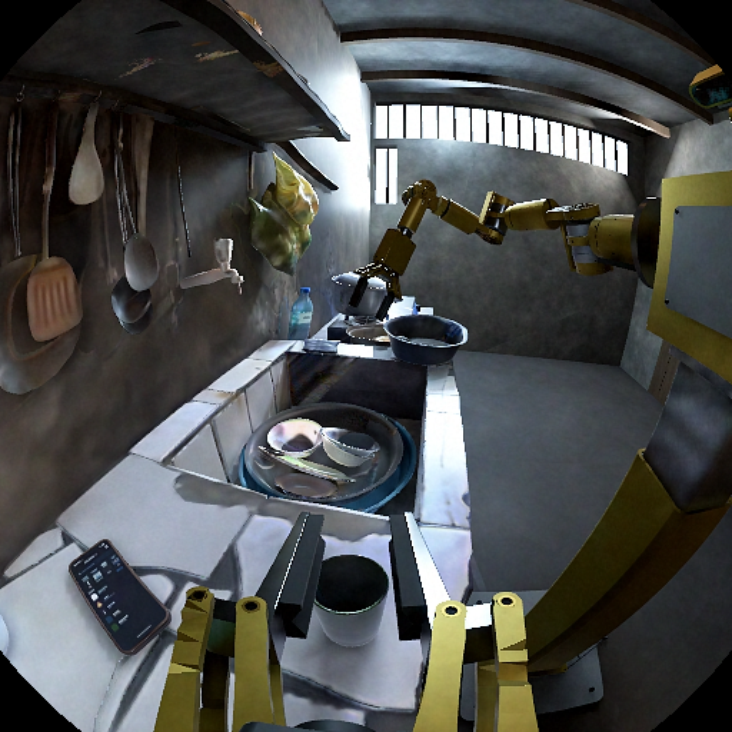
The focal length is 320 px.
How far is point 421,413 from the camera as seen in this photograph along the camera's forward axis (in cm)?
97.8

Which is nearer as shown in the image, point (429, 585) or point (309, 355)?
point (429, 585)

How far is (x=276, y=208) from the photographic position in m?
0.841

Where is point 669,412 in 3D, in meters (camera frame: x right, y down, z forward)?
(0.445, 0.068, 0.314)

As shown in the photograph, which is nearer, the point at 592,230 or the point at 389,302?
the point at 592,230

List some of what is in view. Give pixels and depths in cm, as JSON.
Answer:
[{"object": "black smartphone", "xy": [107, 584], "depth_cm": 23.2}, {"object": "orange spatula", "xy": [47, 290], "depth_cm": 26.6}, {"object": "rice paddle", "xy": [90, 173], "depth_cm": 29.1}]

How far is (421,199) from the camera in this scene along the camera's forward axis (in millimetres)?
727

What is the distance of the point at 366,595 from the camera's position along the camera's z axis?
25.9cm

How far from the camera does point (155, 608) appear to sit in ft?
0.741

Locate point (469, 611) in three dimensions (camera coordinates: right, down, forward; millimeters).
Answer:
(33, 78, 77)

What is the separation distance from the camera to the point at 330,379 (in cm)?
98.7

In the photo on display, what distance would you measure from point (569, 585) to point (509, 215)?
3.047 ft

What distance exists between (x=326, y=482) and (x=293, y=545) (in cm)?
62.2

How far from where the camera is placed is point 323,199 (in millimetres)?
1443

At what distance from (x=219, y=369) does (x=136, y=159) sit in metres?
0.564

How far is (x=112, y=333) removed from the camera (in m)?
0.440

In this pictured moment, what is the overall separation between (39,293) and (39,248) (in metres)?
0.087

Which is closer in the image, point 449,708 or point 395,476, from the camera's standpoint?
point 449,708
